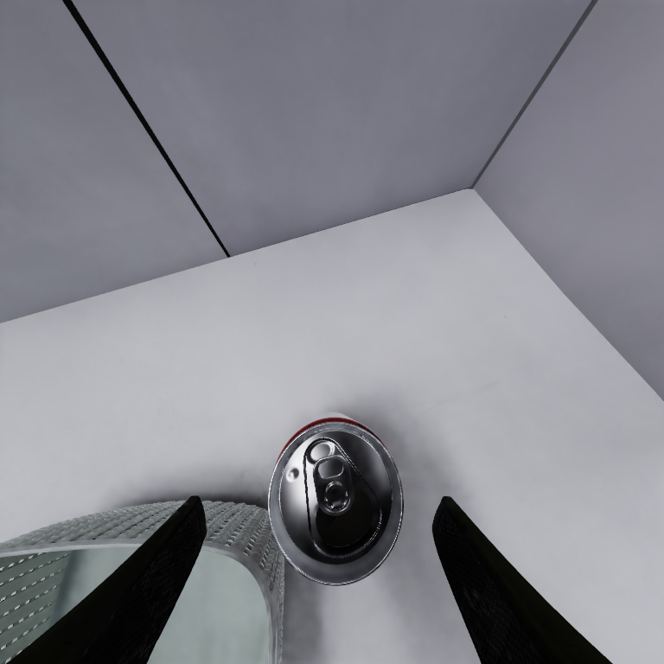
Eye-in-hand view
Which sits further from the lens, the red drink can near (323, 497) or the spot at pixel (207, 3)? The spot at pixel (207, 3)
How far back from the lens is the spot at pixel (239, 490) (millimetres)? Approx. 209 mm
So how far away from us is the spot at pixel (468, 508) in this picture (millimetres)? Approx. 206 mm
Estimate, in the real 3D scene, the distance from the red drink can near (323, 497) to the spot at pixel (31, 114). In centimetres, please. Approx. 28.9 cm
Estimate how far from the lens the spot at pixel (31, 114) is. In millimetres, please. Approx. 140 mm
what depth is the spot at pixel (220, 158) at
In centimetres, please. Approx. 19.7 cm
